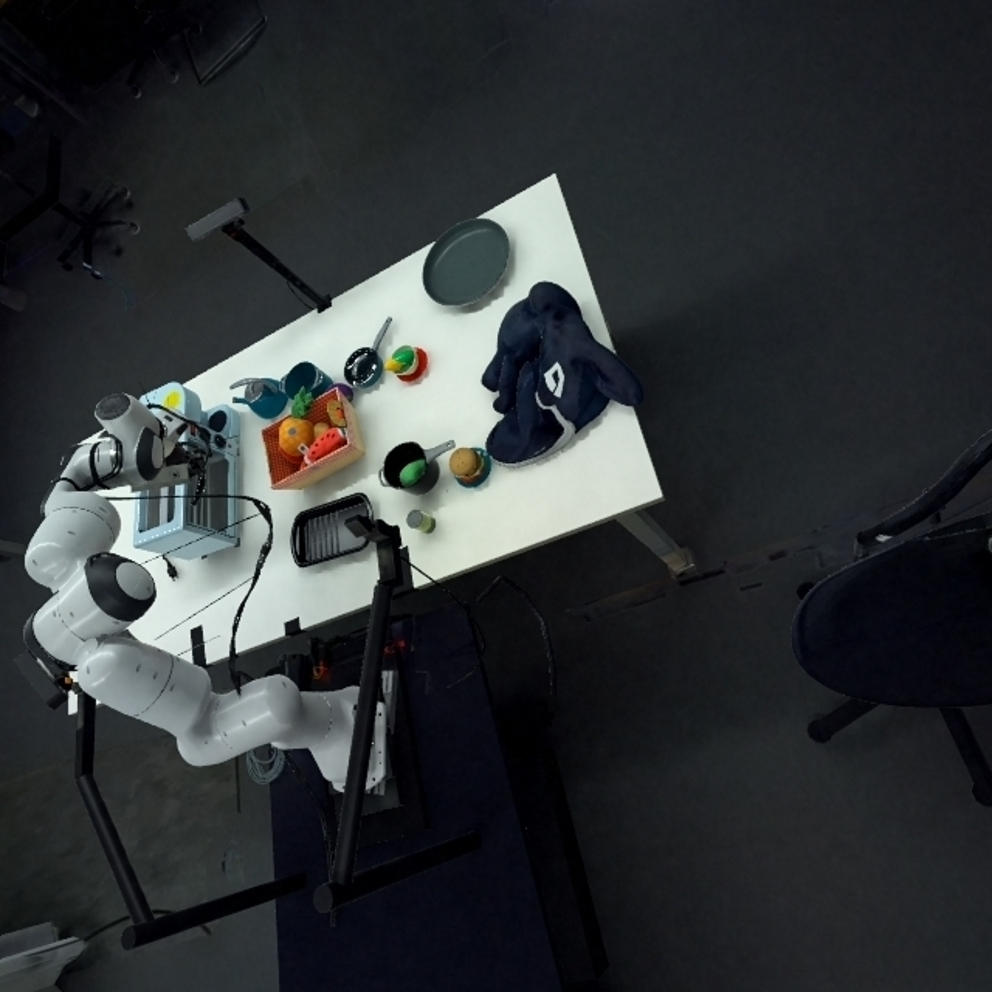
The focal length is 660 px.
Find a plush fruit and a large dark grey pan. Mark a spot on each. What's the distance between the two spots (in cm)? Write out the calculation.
Plush fruit: pixel (293, 434), depth ~ 164.8 cm
Large dark grey pan: pixel (482, 248), depth ~ 172.1 cm
Offset in the image plane ~ 68.0 cm
Depth offset = 172.1 - 164.8 = 7.3 cm
Distance = sqrt(offset in the image plane**2 + depth offset**2) = sqrt(68.0**2 + 7.3**2) = 68.4 cm
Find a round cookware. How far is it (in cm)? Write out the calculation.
Position in the image: (361, 371)
Edges: (346, 381), (375, 351)
Size in the image = sqrt((375 - 346)**2 + (381 - 351)**2) = 42 px
Real size ~ 11.1 cm
Distance from the camera = focal length * real size / size in the image = 660 * 11.1 / 42 = 174.4 cm
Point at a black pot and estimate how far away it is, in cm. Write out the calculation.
Position in the image: (431, 464)
Edges: (391, 449), (440, 474)
Size in the image = sqrt((440 - 391)**2 + (474 - 449)**2) = 55 px
Real size ~ 12.9 cm
Distance from the camera = focal length * real size / size in the image = 660 * 12.9 / 55 = 154.8 cm
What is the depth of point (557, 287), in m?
1.453
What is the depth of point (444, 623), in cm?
153.2
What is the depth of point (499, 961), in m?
1.276
